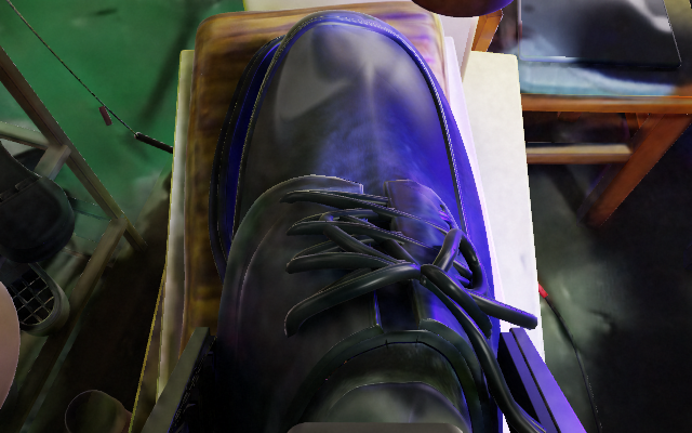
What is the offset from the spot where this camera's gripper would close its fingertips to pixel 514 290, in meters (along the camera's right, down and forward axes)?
(0.128, 0.018, 0.299)

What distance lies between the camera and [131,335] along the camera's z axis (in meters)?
0.97

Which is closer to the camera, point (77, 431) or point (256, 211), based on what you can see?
point (256, 211)

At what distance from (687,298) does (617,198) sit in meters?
0.25

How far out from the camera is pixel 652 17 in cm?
87.5

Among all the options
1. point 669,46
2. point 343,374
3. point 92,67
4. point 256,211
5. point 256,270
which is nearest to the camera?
point 343,374

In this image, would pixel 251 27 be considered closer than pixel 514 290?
Yes

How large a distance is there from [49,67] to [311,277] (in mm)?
1527

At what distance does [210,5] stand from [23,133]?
0.89 meters

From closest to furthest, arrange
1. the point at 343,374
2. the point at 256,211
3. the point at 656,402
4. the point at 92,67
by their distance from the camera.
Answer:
the point at 343,374 < the point at 256,211 < the point at 656,402 < the point at 92,67

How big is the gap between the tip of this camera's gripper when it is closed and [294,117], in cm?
9.5

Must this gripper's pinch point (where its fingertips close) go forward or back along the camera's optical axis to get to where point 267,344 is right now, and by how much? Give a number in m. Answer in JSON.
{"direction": "back", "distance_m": 0.037}

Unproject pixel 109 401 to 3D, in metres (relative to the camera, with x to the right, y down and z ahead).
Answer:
(-0.199, 0.155, 0.502)

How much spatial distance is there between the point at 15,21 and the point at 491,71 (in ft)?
4.58

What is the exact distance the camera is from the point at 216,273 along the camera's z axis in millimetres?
293

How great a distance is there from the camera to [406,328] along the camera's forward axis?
4.57 inches

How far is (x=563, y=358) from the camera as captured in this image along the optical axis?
110.1 centimetres

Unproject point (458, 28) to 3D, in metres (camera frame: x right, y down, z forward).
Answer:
(0.085, -0.141, 0.448)

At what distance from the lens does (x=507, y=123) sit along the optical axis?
0.54 metres

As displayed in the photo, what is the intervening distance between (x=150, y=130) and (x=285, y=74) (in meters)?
1.19

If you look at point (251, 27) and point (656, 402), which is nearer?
point (251, 27)

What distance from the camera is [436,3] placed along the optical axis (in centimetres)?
17.3

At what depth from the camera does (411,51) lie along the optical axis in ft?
0.83

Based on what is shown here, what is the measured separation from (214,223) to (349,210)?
0.459 ft

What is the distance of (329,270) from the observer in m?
0.13

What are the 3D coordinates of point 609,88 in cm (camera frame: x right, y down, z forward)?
(36.7, -17.9, 83.1)

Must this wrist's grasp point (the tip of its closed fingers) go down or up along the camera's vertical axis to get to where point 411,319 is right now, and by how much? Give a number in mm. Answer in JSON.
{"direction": "up", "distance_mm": 20}
